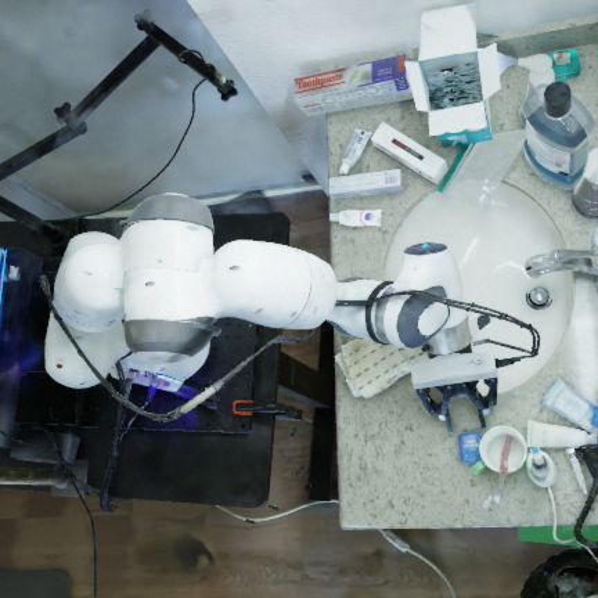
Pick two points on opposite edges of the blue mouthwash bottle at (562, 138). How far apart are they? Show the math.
Real span ≈ 10.7 cm
Opposite edges: (526, 127), (588, 146)
Apparent span = √((588 − 526)² + (146 − 127)²) = 65 px
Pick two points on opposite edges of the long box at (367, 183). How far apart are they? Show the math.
Real span ≈ 14.5 cm
Opposite edges: (329, 188), (402, 180)
Apparent span = √((402 − 329)² + (188 − 180)²) = 73 px
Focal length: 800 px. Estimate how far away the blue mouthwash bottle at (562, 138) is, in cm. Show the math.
Depth = focal length × real span / apparent span = 800 × 10.7 / 65 = 131.7 cm
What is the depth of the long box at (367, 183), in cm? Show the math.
Depth = focal length × real span / apparent span = 800 × 14.5 / 73 = 158.9 cm
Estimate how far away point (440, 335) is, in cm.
129.2
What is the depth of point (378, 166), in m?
1.60
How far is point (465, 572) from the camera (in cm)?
216.8
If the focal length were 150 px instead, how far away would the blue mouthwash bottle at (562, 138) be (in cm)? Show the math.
Depth = focal length × real span / apparent span = 150 × 10.7 / 65 = 24.7 cm
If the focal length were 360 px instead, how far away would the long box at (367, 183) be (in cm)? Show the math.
Depth = focal length × real span / apparent span = 360 × 14.5 / 73 = 71.5 cm
